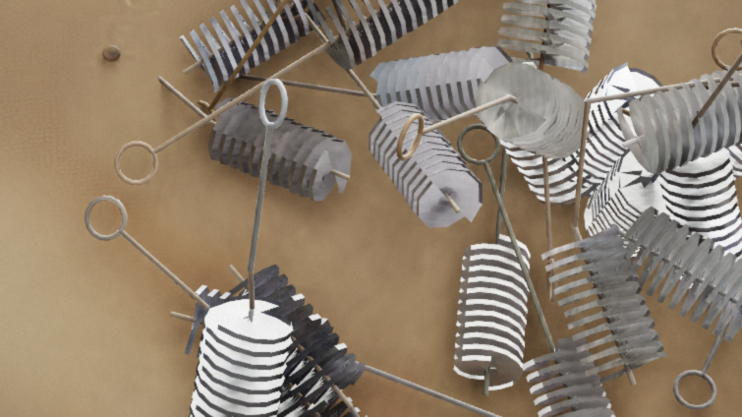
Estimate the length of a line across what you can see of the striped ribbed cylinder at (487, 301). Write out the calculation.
Real size ≈ 1.9 cm
Opposite edges: (459, 299), (526, 304)
Size in pixels = √((526 - 459)² + (304 - 299)²) = 67 px
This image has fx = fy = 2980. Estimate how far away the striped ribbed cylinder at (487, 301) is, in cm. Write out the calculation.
Depth = focal length × real size / size in pixels = 2980 × 1.9 / 67 = 84.5 cm
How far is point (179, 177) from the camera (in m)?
0.855
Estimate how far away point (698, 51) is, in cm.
89.0
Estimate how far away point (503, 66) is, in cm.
79.9
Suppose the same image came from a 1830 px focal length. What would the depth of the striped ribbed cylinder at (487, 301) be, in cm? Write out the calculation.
Depth = focal length × real size / size in pixels = 1830 × 1.9 / 67 = 51.9 cm
